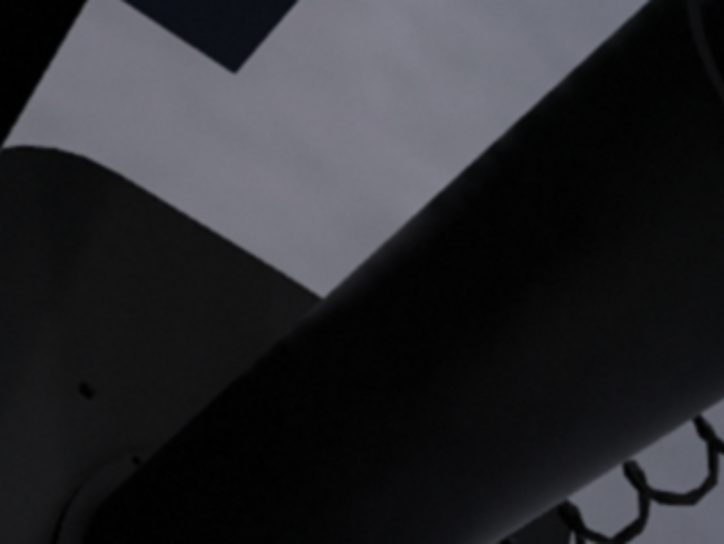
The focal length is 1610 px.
Please report the distance between the lens and the point at <51, 249>. Use inches. Reply in plain English.
The range from the camera to the point at <51, 249> is 45.2 in.
What's the distance to the point at <1, 410> from the camera position, in inches? Reply in plain English.
Measured from the camera, the point at <1, 410> is 41.7 in away.
At what distance from the camera does the point at <613, 542> appear, in inches? Reply in plain English.
The range from the camera to the point at <613, 542> is 35.5 in.
Is the point at <185, 217> farther from the camera than the point at <203, 540>, or is it the other way around? Reply in plain English.
Checking the point at <185, 217> against the point at <203, 540>, the farther from the camera turns out to be the point at <185, 217>.
So how far away from us is the point at <588, 331> in this picture, in inches? Reply in plain English.
From the viewpoint of this photo, the point at <588, 331> is 27.5 in away.
Give me the range from the camera to the point at <556, 378>. Use inches. Reply in plain English.
The point at <556, 378> appears at a camera distance of 28.4 in.
